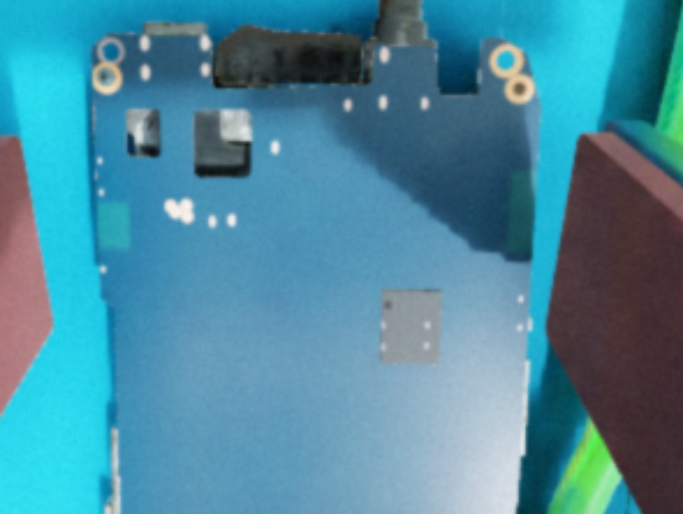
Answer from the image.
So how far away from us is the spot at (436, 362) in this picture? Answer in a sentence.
It's about 9.2 cm away.

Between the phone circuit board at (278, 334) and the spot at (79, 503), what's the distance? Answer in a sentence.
The distance is about 4.0 cm.

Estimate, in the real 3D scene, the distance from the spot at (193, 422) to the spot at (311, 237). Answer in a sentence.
I get 2.9 cm.

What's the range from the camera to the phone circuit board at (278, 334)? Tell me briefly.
Close to 9.1 cm.

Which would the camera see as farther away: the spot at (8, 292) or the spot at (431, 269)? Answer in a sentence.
I'd go with the spot at (431, 269).

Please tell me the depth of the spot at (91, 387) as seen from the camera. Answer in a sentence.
It's about 9.7 cm away.

